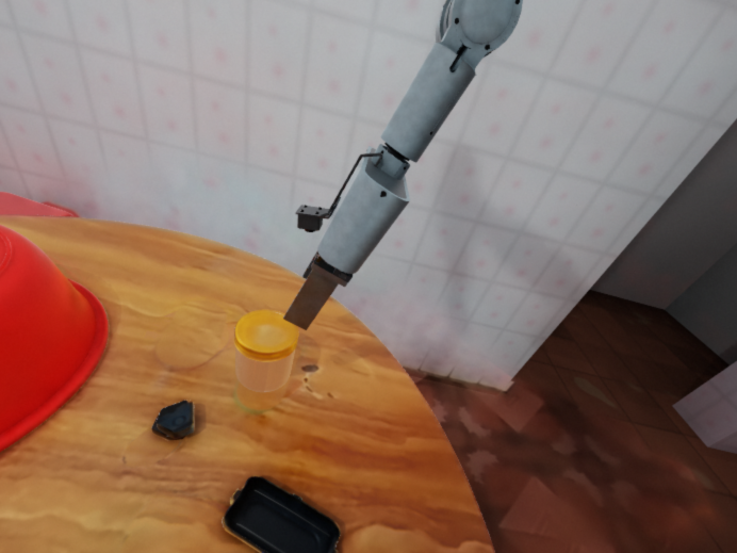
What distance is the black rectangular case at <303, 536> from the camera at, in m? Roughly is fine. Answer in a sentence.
From the lens, the black rectangular case at <303, 536> is about 0.31 metres away.

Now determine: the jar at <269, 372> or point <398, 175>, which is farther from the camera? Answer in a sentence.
Measured from the camera, the farther of the jar at <269, 372> and point <398, 175> is the jar at <269, 372>.

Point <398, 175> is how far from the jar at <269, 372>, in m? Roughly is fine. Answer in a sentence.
The actual distance between the jar at <269, 372> and point <398, 175> is close to 0.29 metres.

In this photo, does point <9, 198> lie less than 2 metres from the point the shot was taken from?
yes

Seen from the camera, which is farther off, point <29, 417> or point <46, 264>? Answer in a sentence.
Looking at point <29, 417> and point <46, 264>, the one further back is point <46, 264>.

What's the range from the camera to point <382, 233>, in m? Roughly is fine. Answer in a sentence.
The depth at point <382, 233> is 0.28 metres.

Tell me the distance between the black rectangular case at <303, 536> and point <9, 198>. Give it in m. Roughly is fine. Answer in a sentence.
The 3D distance between the black rectangular case at <303, 536> and point <9, 198> comes to 1.37 metres.

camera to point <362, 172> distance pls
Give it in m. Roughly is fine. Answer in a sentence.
Seen from the camera, point <362, 172> lies at a depth of 0.25 metres.

